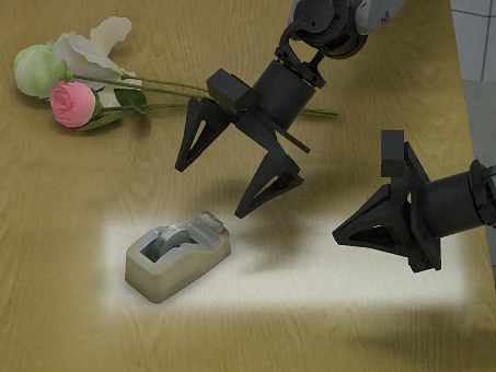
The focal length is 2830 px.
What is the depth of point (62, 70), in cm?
314.4
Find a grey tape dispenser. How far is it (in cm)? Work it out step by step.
Position in the image: (161, 259)
Edges: (129, 284), (222, 222)
Size in pixels = √((222 - 129)² + (284 - 222)²) = 112 px
Real size ≈ 12.0 cm
Depth = focal length · real size / size in pixels = 2830 · 12.0 / 112 = 303.2 cm
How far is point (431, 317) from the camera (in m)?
2.96
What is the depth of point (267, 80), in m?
2.95
